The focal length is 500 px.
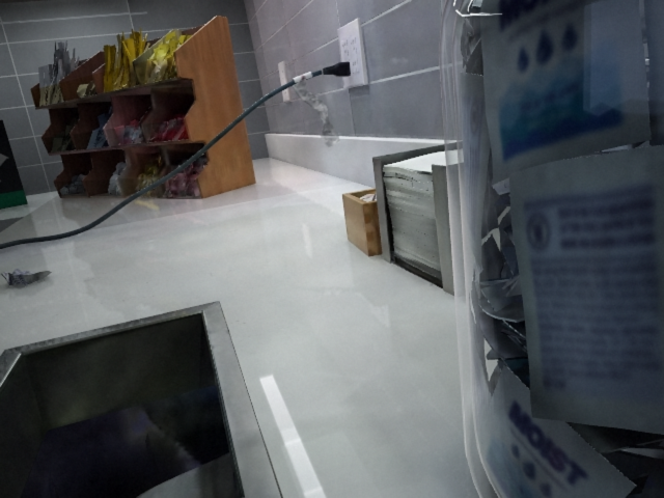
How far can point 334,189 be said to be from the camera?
1.05m

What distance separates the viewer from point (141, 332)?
45.3 centimetres

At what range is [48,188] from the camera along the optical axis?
1.81 meters

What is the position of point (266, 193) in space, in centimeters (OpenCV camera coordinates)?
(-14.7, -12.4, 111.8)

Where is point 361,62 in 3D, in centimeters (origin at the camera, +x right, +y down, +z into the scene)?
(5.6, -35.3, 94.8)

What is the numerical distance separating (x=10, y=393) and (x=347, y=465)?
0.949ft

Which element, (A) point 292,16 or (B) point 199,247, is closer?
(B) point 199,247

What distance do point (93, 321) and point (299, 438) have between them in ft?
0.99

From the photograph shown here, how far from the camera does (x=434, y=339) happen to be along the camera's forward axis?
35.7cm

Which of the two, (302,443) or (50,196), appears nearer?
(302,443)

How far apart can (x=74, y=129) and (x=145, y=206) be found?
1.486 feet

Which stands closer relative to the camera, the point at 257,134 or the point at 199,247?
the point at 199,247

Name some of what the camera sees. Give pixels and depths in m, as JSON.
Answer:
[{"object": "crumpled packet", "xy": [27, 279], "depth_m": 0.635}, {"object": "power cord", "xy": [163, 181], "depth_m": 0.935}]

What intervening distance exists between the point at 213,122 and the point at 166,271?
645 mm

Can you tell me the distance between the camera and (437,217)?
1.374ft

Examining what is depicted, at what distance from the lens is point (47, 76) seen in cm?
144.5

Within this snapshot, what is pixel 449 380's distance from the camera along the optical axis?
11.98 inches

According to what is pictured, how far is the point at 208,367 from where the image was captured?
1.575ft
